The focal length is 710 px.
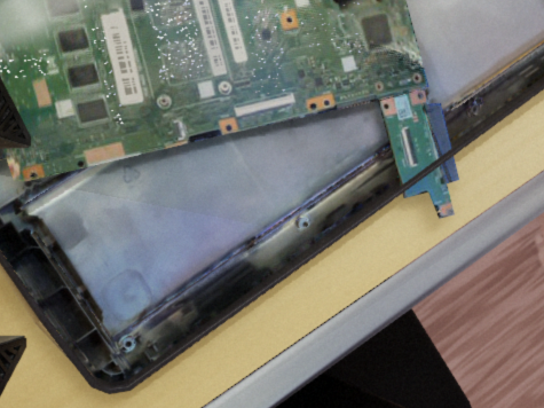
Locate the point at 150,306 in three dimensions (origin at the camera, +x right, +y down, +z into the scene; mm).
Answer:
(-53, 45, 311)

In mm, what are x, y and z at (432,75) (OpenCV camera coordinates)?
(83, -67, 367)

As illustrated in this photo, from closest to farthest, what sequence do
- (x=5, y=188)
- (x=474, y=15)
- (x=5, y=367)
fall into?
(x=5, y=367) → (x=5, y=188) → (x=474, y=15)

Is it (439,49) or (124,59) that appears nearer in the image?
(124,59)

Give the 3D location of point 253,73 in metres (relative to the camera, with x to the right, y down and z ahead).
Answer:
(-0.008, -0.059, 0.323)

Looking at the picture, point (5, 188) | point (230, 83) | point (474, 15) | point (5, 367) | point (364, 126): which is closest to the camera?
point (5, 367)

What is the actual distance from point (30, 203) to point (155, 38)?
0.088 metres

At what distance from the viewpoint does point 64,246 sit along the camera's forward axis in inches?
11.91

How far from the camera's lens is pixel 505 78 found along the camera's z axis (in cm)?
38.0

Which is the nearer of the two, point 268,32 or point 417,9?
point 268,32

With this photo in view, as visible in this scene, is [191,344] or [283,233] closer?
[191,344]

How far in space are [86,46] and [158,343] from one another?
131mm

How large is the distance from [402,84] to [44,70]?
168mm

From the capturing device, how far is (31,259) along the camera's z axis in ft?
0.975

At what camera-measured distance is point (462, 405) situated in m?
1.318

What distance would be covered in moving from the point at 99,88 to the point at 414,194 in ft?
0.519

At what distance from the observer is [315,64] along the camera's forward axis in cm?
33.4

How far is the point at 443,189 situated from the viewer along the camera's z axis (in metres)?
0.356

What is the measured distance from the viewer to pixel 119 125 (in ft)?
0.993

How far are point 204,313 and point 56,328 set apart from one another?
2.51 inches

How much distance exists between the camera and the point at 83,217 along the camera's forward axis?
12.08 inches

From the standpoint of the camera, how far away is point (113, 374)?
0.303 meters

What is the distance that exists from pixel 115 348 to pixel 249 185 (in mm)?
95
